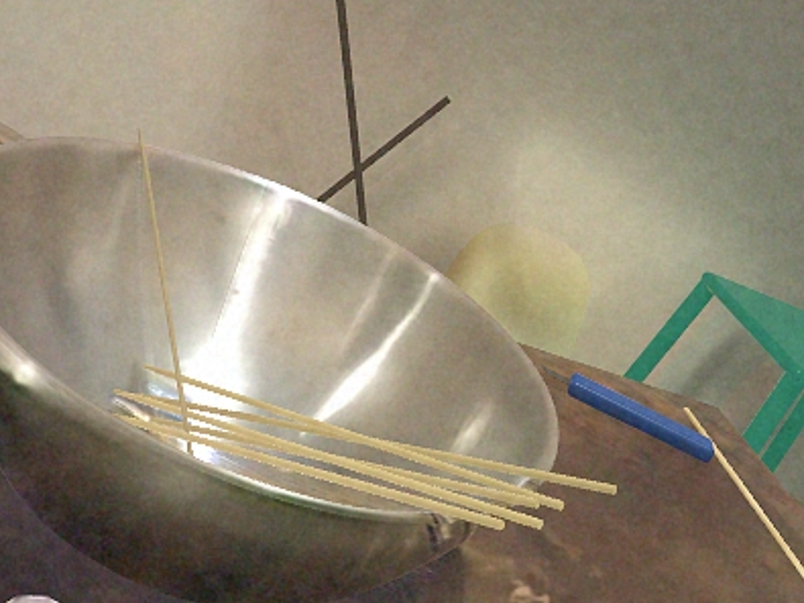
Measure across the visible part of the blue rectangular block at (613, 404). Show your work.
Actual size ≈ 13.0 cm
Edges: (543, 369), (714, 454)
Size in the image = √((714 - 543)² + (454 - 369)²) = 191 px
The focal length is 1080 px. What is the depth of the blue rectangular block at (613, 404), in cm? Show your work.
Distance from the camera = focal length × actual size / size in the image = 1080 × 13.0 / 191 = 73.5 cm
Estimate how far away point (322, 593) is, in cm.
36.6
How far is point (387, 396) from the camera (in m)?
0.51
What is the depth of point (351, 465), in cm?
38.1
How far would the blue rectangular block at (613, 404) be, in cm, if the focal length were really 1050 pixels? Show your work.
Distance from the camera = focal length × actual size / size in the image = 1050 × 13.0 / 191 = 71.5 cm
